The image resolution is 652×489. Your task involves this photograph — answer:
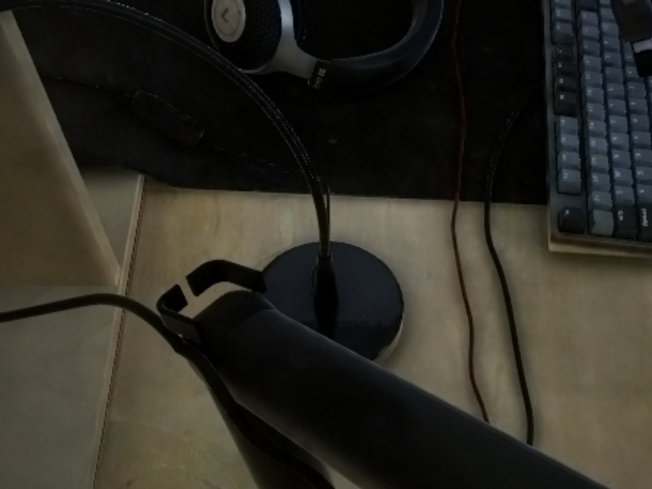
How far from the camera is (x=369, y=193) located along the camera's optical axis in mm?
777

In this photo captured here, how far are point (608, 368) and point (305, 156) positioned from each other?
29.4 centimetres

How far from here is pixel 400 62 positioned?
2.658ft

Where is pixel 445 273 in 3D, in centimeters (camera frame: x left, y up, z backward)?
(-9.7, -2.4, -73.3)

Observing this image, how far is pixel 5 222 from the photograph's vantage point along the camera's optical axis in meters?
0.643

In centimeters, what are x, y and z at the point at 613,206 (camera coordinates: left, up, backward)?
(-23.3, 3.1, -73.4)

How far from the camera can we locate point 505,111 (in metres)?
0.826

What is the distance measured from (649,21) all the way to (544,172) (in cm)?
14.8

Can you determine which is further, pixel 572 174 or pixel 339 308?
pixel 572 174

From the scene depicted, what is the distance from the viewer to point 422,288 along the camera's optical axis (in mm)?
726

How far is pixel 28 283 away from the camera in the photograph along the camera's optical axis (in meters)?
0.712

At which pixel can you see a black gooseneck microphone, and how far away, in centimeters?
[344, 292], 70.0 centimeters

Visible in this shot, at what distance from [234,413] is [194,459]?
29.3 cm

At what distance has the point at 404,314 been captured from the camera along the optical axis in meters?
0.712

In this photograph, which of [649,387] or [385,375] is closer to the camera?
[385,375]

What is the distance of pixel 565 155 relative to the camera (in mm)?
748

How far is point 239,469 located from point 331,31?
17.71 inches

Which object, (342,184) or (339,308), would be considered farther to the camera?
(342,184)
